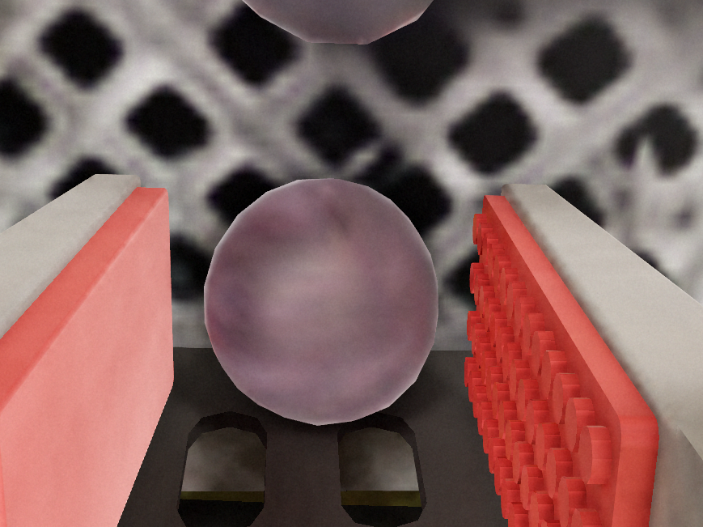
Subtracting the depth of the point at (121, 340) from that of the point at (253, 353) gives 2 centimetres.
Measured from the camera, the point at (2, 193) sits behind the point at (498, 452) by 3 centimetres.
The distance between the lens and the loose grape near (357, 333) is 10 centimetres.
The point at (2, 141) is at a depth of 12 centimetres.
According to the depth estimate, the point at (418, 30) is 12 centimetres from the camera.
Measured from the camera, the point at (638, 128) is 12 centimetres away.
